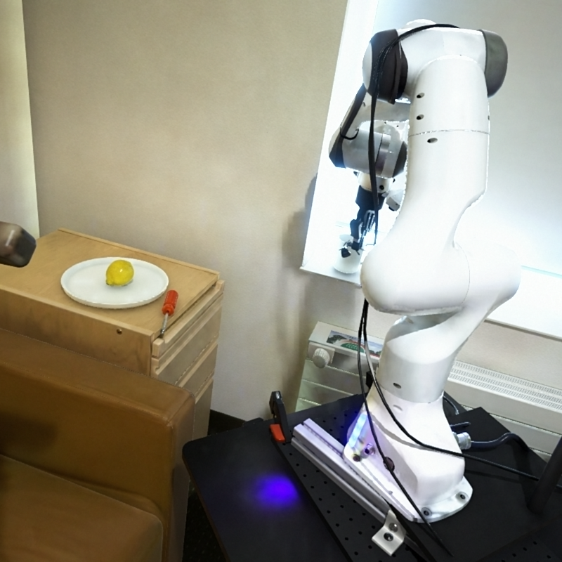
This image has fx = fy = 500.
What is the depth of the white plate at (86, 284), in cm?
124.1
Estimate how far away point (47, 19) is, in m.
1.451
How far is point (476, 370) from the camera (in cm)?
148.3
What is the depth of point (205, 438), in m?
0.902
